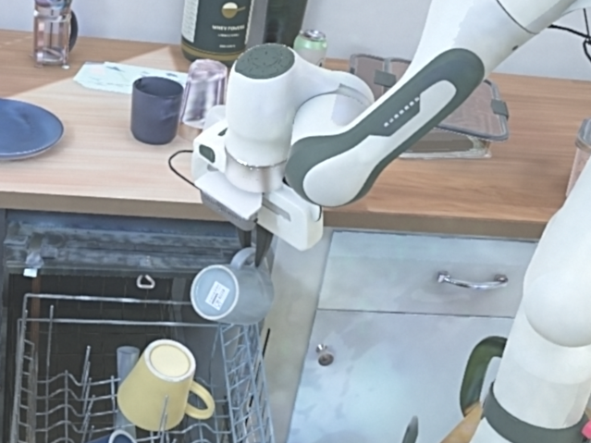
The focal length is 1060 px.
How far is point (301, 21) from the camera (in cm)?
214.0
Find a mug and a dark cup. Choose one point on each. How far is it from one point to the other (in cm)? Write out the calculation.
Mug: at (230, 283), depth ≈ 143.3 cm
Dark cup: at (153, 102), depth ≈ 172.8 cm
Offset across the image ≈ 30.9 cm
Depth offset = 172.8 - 143.3 = 29.5 cm
Total distance = sqrt(offset across the image^2 + depth offset^2) = sqrt(30.9^2 + 29.5^2) = 42.7 cm
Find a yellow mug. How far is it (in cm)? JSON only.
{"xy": [137, 403], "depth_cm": 160.5}
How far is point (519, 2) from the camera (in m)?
1.08
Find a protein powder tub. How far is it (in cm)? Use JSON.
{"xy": [215, 37], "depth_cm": 207.4}
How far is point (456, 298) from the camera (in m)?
1.82
